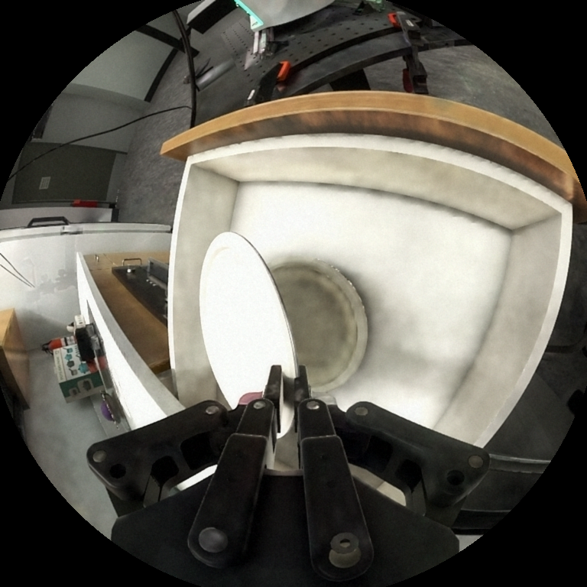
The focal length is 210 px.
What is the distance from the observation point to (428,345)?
19.4 cm

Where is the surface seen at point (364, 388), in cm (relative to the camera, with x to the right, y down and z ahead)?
(8.8, 11.9, 23.6)

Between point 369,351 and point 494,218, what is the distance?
0.204m

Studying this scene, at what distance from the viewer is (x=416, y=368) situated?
20.2cm

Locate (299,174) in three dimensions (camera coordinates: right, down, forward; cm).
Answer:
(0.7, -13.5, 21.5)

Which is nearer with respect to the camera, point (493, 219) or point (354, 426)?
point (354, 426)

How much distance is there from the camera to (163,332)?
1.298ft

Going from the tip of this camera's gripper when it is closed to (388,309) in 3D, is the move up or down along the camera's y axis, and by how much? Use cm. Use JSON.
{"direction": "up", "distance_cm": 3.4}

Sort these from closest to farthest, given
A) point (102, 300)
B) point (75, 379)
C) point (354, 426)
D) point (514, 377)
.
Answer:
point (354, 426) → point (514, 377) → point (102, 300) → point (75, 379)

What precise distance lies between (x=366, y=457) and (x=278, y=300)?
0.278 feet

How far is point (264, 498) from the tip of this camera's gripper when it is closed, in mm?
86

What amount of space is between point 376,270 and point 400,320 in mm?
60

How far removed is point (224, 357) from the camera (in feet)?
0.740

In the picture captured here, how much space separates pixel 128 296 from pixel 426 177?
2.376 ft

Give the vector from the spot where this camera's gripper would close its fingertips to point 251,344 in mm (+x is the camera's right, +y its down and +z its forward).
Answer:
(-33, -9, 51)

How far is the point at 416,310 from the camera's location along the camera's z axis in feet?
0.649

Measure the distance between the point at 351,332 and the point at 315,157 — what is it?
0.591 feet

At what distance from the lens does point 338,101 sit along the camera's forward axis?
0.092 m

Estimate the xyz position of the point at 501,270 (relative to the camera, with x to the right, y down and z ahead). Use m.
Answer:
(0.217, -0.024, 0.143)

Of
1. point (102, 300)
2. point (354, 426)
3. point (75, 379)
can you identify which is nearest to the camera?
point (354, 426)

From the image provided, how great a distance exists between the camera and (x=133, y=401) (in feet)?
0.932

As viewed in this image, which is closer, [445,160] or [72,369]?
[445,160]

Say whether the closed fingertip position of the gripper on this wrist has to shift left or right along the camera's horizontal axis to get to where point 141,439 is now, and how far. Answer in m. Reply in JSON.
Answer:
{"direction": "left", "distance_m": 0.047}

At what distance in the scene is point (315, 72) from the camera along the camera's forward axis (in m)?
0.175

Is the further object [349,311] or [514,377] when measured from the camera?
[349,311]

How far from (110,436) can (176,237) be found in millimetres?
954

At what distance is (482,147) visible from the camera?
69 millimetres
